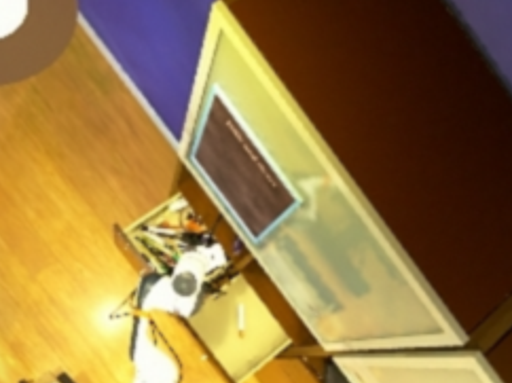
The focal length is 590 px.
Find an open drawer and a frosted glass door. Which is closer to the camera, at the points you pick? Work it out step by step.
Open drawer: pixel (161, 208), depth ≈ 201.3 cm
Frosted glass door: pixel (324, 212), depth ≈ 113.2 cm
Comparison: 113.2 < 201.3
Answer: frosted glass door
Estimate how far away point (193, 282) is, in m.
1.59
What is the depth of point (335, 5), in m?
1.02
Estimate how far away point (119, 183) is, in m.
3.00
